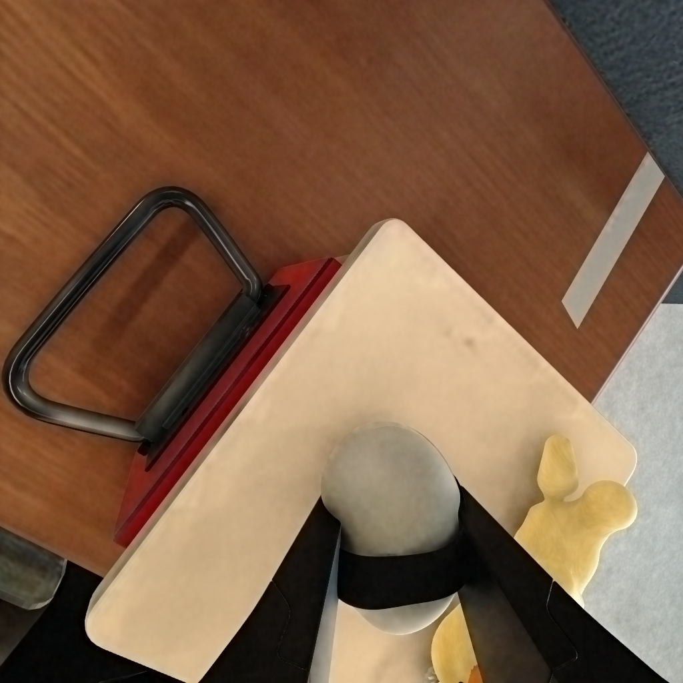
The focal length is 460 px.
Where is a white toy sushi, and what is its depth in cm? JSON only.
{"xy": [383, 471], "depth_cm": 10.0}
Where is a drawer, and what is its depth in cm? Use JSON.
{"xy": [197, 404], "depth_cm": 16.4}
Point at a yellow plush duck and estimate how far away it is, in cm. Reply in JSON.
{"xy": [561, 522], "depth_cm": 15.2}
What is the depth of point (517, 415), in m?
0.165
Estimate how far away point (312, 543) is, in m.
0.095
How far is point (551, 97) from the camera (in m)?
0.277
